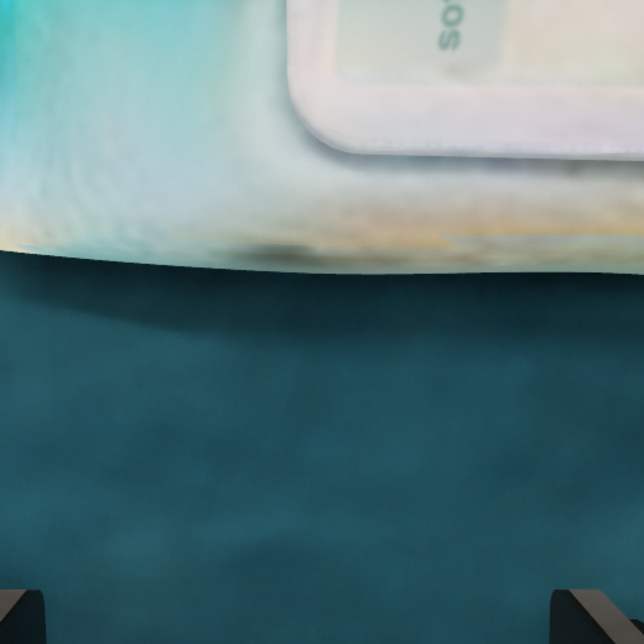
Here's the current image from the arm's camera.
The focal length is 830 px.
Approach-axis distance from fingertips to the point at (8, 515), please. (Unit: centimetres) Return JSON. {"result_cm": 2.5}
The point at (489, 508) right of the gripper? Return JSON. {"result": true}
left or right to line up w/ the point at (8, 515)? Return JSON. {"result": "left"}
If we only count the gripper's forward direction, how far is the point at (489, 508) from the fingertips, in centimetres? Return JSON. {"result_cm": 2.6}
